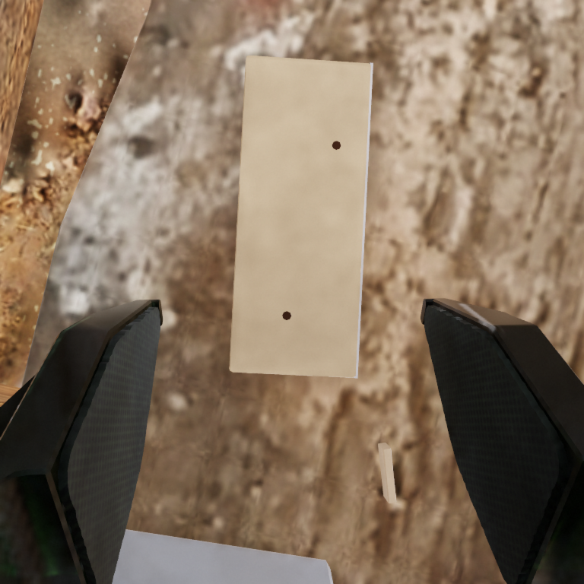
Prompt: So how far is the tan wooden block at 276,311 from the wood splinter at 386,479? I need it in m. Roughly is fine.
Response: 0.05 m

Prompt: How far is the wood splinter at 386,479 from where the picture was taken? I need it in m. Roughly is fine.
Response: 0.12 m

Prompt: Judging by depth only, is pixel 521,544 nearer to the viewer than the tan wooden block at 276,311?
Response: Yes

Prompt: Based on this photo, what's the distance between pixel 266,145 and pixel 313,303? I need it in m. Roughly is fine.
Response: 0.04 m

